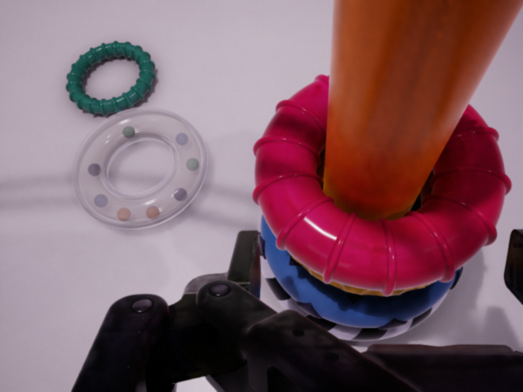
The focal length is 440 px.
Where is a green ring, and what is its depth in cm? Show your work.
Pixel: (131, 50)
Edge pixels: (68, 92), (153, 62)
Size in pixels = sqrt((153 - 68)^2 + (92 - 62)^2) = 90 px
Physical size: about 6.2 cm
Distance from the camera = focal length * physical size / size in pixels = 440 * 6.2 / 90 = 30.3 cm
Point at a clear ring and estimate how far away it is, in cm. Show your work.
Pixel: (192, 169)
Edge pixels: (77, 199), (202, 136)
Size in pixels = sqrt((202 - 77)^2 + (199 - 136)^2) = 140 px
Physical size: about 8.1 cm
Distance from the camera = focal length * physical size / size in pixels = 440 * 8.1 / 140 = 25.5 cm
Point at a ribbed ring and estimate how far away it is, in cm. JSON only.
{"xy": [341, 242], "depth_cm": 14.7}
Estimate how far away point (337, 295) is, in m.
0.188
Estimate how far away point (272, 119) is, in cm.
17.7
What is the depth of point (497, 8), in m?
0.080
